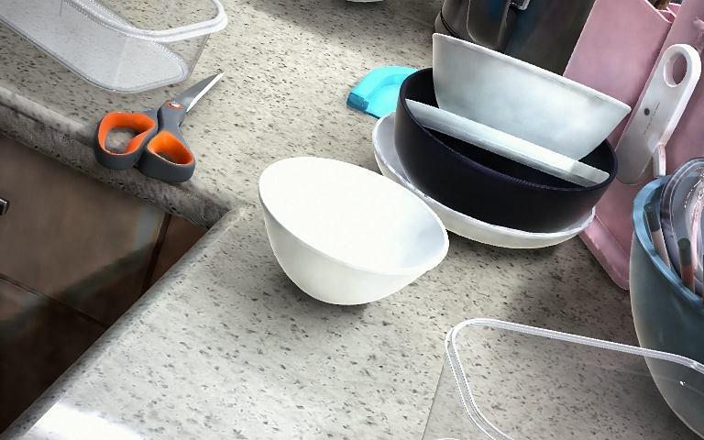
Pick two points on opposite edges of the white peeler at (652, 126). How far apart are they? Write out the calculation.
Actual size ≈ 11.1 cm
Opposite edges: (632, 185), (682, 44)
Size in the image = √((682 − 632)² + (185 − 44)²) = 150 px
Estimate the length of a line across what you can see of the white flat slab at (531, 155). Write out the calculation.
Actual size ≈ 14.6 cm
Opposite edges: (408, 108), (602, 182)
Size in the image = √((602 − 408)² + (182 − 108)²) = 208 px
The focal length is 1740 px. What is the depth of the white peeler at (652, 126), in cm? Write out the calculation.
Depth = focal length × actual size ÷ size in the image = 1740 × 11.1 ÷ 150 = 128.8 cm
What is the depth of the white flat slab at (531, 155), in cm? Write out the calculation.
Depth = focal length × actual size ÷ size in the image = 1740 × 14.6 ÷ 208 = 122.1 cm
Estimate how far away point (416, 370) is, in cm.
109.7
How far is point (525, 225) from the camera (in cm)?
122.3
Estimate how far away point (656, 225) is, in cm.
106.8
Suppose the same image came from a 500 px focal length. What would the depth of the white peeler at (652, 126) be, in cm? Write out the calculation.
Depth = focal length × actual size ÷ size in the image = 500 × 11.1 ÷ 150 = 37.0 cm
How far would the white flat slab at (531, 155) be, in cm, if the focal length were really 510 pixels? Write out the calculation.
Depth = focal length × actual size ÷ size in the image = 510 × 14.6 ÷ 208 = 35.8 cm
